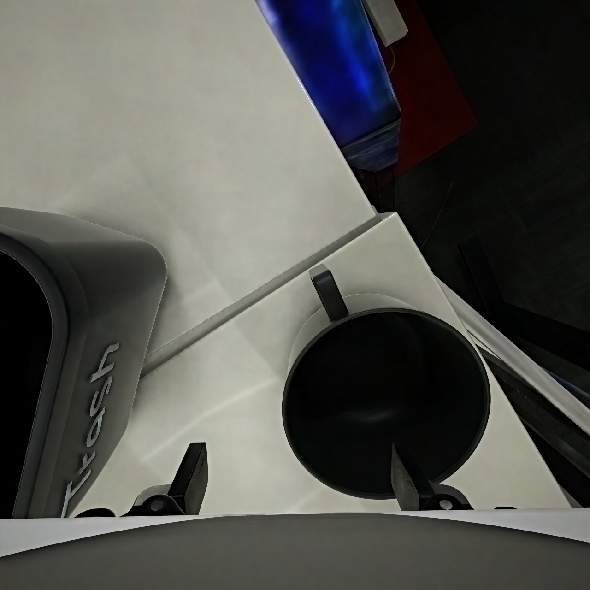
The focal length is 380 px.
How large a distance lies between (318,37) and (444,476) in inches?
14.20

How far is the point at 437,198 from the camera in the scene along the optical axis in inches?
51.79

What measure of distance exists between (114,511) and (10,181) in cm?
29.4

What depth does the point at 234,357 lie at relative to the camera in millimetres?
315

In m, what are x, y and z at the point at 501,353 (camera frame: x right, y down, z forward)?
(0.210, 0.059, 0.383)

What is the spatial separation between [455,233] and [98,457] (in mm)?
1342

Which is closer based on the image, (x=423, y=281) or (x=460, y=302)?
(x=423, y=281)

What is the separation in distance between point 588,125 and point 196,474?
1655 mm

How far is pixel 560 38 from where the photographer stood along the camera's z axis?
1.223 metres

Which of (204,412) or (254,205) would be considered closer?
(254,205)

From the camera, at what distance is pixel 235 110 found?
0.280 m

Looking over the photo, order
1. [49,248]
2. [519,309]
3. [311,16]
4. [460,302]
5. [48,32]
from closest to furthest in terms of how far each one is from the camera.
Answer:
[49,248]
[48,32]
[311,16]
[460,302]
[519,309]

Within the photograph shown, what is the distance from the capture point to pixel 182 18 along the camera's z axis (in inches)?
10.57

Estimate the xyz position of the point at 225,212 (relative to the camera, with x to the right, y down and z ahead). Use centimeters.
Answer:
(-5.4, -6.4, 29.4)

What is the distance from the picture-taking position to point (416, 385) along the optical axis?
0.313 m

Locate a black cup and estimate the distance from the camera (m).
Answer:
(356, 358), 0.313 m

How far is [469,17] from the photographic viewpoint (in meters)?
1.211

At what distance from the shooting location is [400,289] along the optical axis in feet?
1.003
